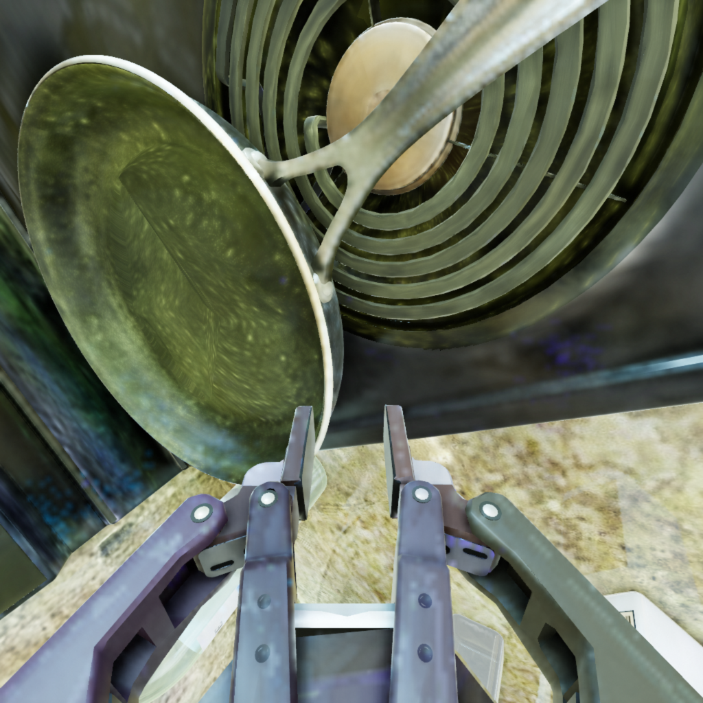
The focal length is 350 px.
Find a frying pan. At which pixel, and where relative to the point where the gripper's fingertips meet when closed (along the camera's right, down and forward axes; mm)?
(222, 332), offset (-97, -45, 117)

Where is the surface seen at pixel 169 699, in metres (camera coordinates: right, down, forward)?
(-0.224, 0.427, 0.425)

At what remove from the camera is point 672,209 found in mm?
125

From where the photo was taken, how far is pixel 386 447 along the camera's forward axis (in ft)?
0.444

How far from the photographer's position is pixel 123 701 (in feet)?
0.249

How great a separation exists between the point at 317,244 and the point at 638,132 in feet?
0.416

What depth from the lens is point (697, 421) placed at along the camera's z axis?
0.631ft

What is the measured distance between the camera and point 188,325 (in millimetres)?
281

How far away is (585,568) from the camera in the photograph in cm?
27.2

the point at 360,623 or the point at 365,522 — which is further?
the point at 365,522

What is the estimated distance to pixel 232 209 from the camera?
0.680 ft

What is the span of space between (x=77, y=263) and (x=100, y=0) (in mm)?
178

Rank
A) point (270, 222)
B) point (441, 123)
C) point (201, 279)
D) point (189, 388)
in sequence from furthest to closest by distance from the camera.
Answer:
point (189, 388) → point (201, 279) → point (270, 222) → point (441, 123)

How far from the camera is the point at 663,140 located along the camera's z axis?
122 millimetres

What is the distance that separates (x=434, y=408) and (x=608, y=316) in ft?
0.327

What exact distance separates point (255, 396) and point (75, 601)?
13.82 inches

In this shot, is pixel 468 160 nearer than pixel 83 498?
Yes

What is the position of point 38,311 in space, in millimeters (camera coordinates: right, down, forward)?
(-326, -42, 360)
